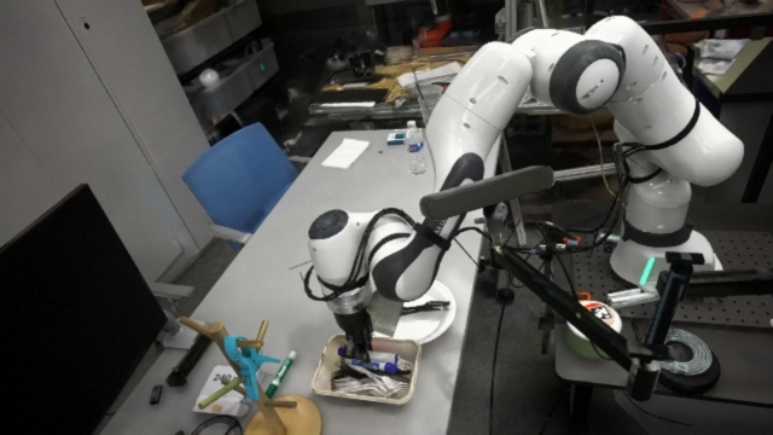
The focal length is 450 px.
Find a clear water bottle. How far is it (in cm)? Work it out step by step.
Location: (418, 148)
Edges: (411, 127), (419, 173)
Span in the image = √((419 - 411)² + (173 - 127)²) = 47 px
Actual span ≈ 17.1 cm
Distance from the camera = focal length · actual span / span in the image = 450 · 17.1 / 47 = 163.7 cm
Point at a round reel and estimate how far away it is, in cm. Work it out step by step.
Location: (705, 378)
Edges: (665, 387), (719, 366)
Span in the image = √((719 - 665)² + (387 - 366)²) = 58 px
Actual span ≈ 10.3 cm
Distance from the camera = focal length · actual span / span in the image = 450 · 10.3 / 58 = 79.9 cm
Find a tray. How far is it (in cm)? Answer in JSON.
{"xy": [402, 349], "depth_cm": 100.2}
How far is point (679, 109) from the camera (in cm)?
74.5
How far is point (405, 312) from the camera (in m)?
1.10
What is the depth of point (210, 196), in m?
1.75
